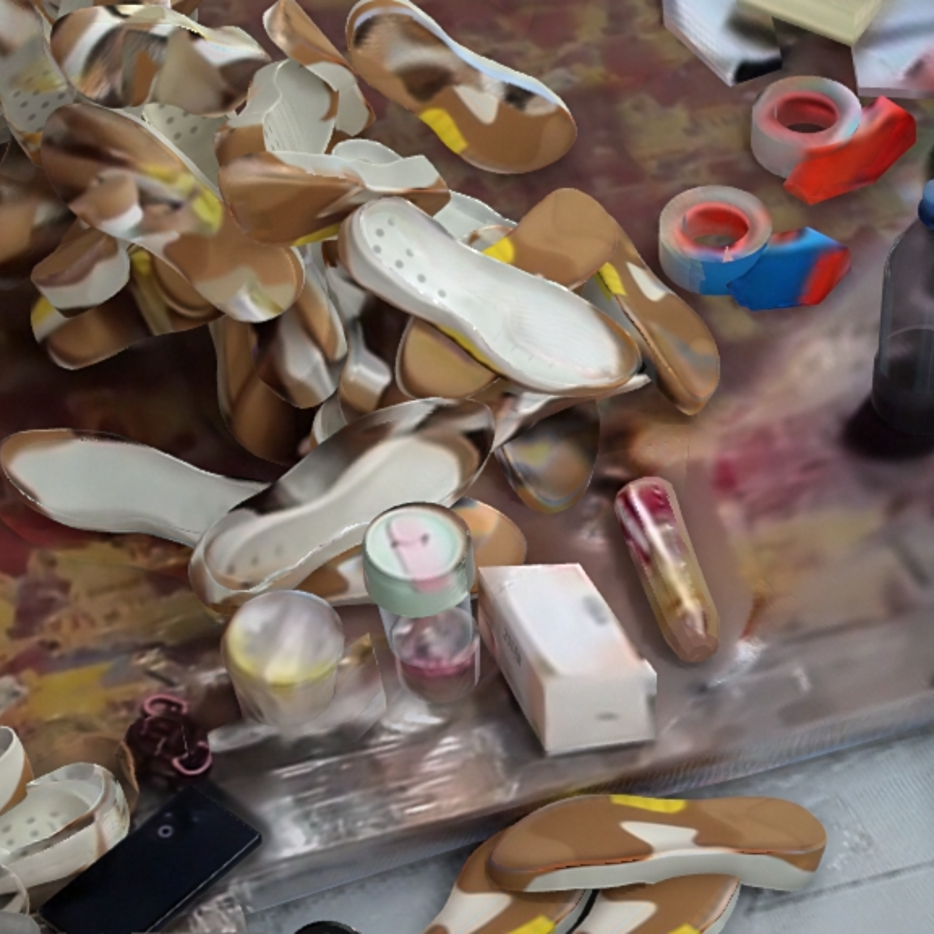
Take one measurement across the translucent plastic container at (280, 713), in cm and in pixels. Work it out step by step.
True span ≈ 14.7 cm
Endpoints: (207, 736), (382, 681)
Span in the image = √((382 - 207)² + (736 - 681)²) = 183 px
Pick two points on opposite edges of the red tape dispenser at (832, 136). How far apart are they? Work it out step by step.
True span ≈ 13.5 cm
Endpoints: (777, 81), (877, 180)
Span in the image = √((877 - 777)² + (180 - 81)²) = 141 px
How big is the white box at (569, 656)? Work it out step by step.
True span ≈ 16.3 cm
Endpoints: (519, 566), (617, 742)
Span in the image = √((617 - 519)² + (742 - 566)²) = 201 px
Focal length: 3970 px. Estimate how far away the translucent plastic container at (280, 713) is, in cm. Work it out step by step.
Depth = focal length × true span / span in the image = 3970 × 14.7 / 183 = 318.9 cm
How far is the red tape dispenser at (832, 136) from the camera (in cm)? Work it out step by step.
Depth = focal length × true span / span in the image = 3970 × 13.5 / 141 = 380.1 cm
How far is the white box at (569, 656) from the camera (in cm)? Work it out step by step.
Depth = focal length × true span / span in the image = 3970 × 16.3 / 201 = 321.9 cm
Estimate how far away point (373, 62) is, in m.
3.483
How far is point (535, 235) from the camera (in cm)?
337.7
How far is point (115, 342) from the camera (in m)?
3.414
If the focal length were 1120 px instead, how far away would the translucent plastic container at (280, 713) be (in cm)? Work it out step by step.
Depth = focal length × true span / span in the image = 1120 × 14.7 / 183 = 90.0 cm
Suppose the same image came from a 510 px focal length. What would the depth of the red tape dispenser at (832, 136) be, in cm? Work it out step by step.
Depth = focal length × true span / span in the image = 510 × 13.5 / 141 = 48.8 cm
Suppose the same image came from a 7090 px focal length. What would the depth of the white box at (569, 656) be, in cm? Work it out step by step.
Depth = focal length × true span / span in the image = 7090 × 16.3 / 201 = 575.0 cm
